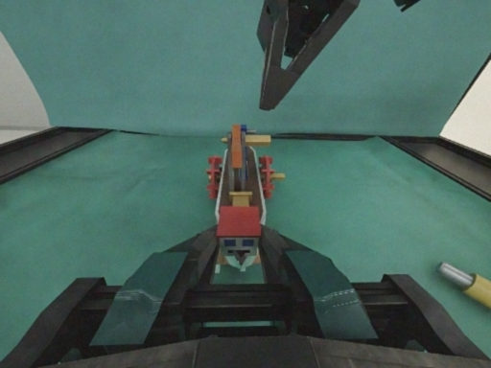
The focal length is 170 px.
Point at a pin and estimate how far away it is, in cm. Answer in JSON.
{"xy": [250, 138], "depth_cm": 17.2}
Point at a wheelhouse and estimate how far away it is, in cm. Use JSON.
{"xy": [236, 218], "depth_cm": 13.5}
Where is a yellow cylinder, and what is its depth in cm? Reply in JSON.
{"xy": [479, 290], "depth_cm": 15.5}
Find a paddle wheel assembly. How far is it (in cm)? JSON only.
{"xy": [267, 174], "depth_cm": 22.9}
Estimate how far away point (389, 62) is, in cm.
39.8
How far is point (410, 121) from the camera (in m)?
0.464
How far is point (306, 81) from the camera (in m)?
0.428
